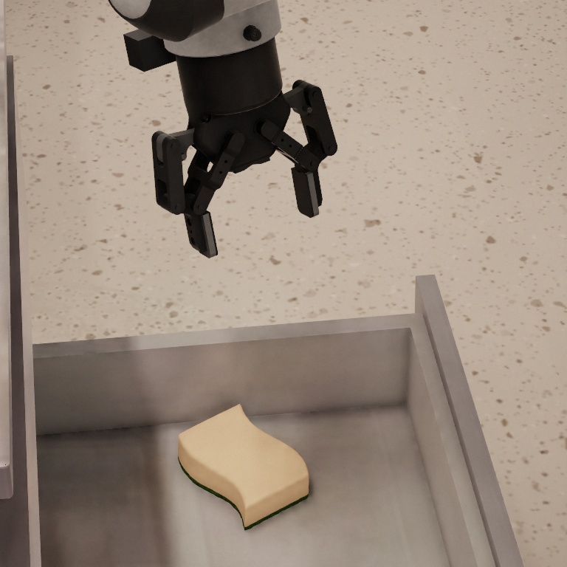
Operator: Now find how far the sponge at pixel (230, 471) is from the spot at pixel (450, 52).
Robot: Approximately 4.8 ft.
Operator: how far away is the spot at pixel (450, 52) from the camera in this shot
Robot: Approximately 10.0 ft.
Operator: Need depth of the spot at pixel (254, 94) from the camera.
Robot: Approximately 4.9 ft.
